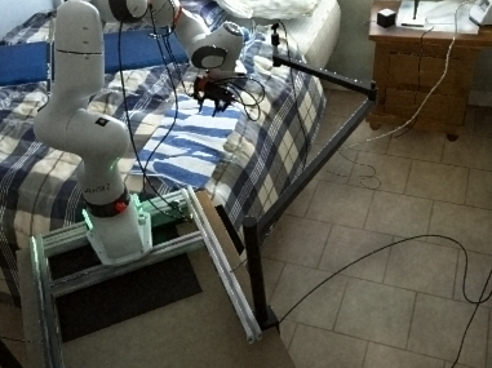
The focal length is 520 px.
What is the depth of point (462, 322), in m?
2.144
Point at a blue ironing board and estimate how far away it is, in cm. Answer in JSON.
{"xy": [20, 65], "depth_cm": 241.8}
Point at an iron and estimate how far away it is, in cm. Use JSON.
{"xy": [487, 17], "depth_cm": 252.4}
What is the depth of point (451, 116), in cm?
279.6
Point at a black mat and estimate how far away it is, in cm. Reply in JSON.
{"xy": [102, 306], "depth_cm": 138.1}
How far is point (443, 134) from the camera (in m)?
3.010
